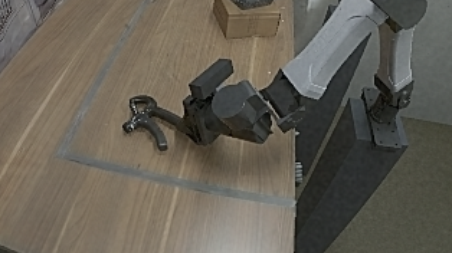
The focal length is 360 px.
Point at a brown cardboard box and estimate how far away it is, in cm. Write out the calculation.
Position in the image: (245, 25)
Endpoints: (213, 10), (277, 27)
Span in pixels = sqrt((277 - 213)^2 + (27 - 10)^2) = 66 px
Real span ≈ 19.9 cm
Depth = focal length * real span / span in pixels = 360 * 19.9 / 66 = 108.5 cm
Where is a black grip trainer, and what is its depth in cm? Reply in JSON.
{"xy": [161, 141], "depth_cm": 66.7}
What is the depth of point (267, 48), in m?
1.006
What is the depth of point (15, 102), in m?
0.703
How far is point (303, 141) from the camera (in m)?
1.573
